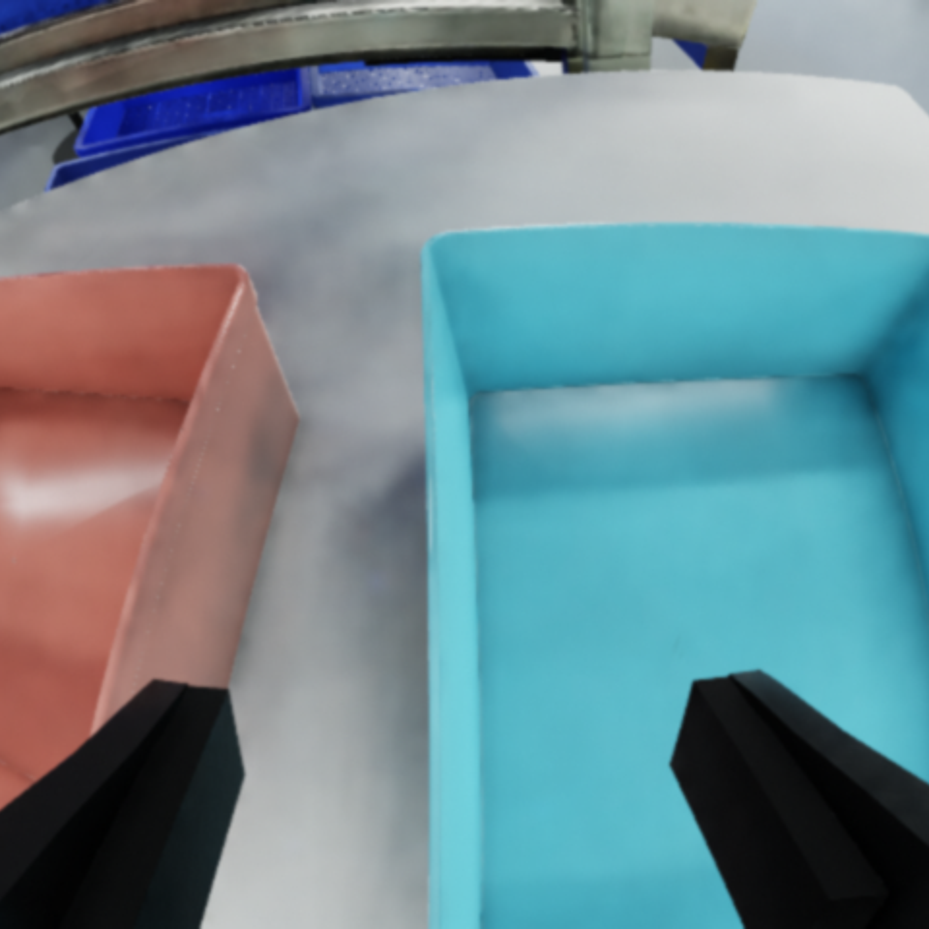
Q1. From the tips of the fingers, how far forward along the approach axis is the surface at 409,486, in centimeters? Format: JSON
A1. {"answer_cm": 19.4}

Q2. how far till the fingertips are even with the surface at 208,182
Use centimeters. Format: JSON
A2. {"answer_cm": 37.8}

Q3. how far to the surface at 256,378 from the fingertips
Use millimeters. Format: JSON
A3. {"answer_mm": 186}

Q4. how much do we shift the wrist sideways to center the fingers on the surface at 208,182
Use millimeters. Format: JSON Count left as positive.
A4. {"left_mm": 158}

